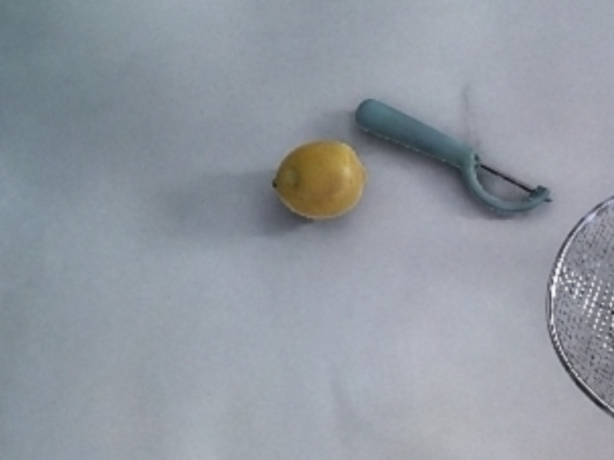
Question: For my lab report, what is the width of the yellow lemon at (314,184)?
A) 0.2 feet
B) 0.4 feet
Answer: A

Question: what depth is the green peeler at (461,154) at
A) 10.7 feet
B) 5.2 feet
C) 7.5 feet
D) 3.7 feet
Answer: C

Question: What is the depth value of the yellow lemon at (314,184)?
A) 15.0 feet
B) 7.4 feet
C) 1.8 feet
D) 3.6 feet
Answer: B

